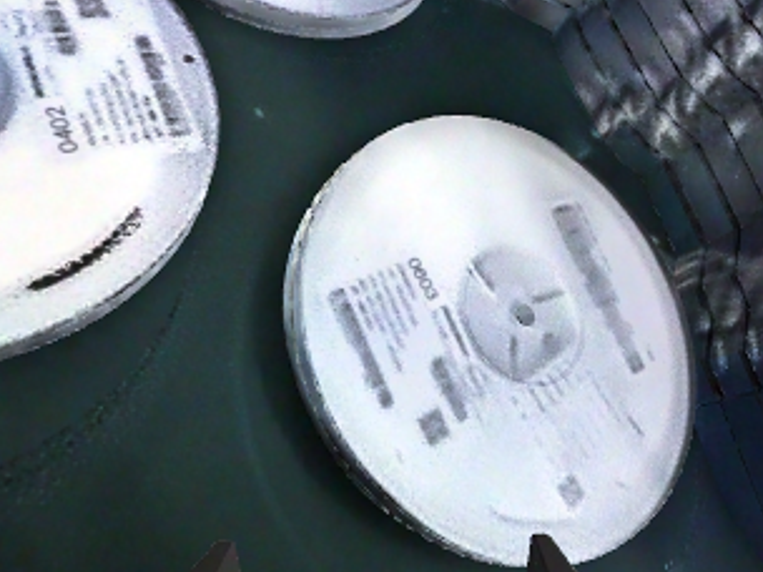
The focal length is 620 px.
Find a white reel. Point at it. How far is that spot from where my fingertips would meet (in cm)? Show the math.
Where the fingertips would meet: pixel (382, 560), depth ~ 11.5 cm
White reel: pixel (543, 440), depth ~ 22.1 cm
Ahead = object depth - fingertip depth = 22.1 - 11.5 = 10.6 cm
Right of the fingertips ~ 5.2 cm
Down from the fingertips ~ 0.4 cm
Straight-line distance = sqrt(ahead**2 + right**2 + down**2) = sqrt(10.6**2 + 5.2**2 + 0.4**2) = 11.8 cm
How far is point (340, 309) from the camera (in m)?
0.204
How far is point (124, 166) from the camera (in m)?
0.200
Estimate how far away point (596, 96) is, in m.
0.325
